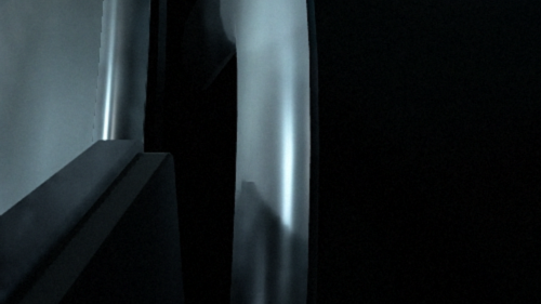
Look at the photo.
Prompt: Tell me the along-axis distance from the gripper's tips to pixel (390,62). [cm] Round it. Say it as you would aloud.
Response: Seven centimetres.

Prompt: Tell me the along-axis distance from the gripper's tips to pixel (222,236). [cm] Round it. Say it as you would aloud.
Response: Four centimetres.

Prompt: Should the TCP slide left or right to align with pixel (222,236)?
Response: Left.

